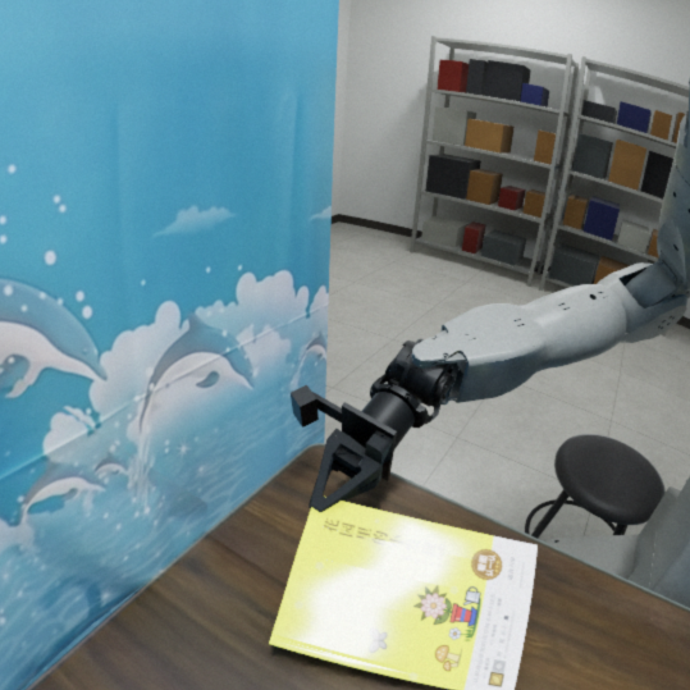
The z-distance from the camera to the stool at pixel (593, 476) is 1.099 m.
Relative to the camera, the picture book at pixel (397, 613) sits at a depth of 0.422 m.
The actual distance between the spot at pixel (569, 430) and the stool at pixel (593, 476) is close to 1.030 m.
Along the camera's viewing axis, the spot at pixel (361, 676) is 0.406 m out.
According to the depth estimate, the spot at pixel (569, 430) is 2.054 m from the camera.
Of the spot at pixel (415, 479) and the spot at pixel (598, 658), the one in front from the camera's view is the spot at pixel (598, 658).
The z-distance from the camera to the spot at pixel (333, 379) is 2.282 m.
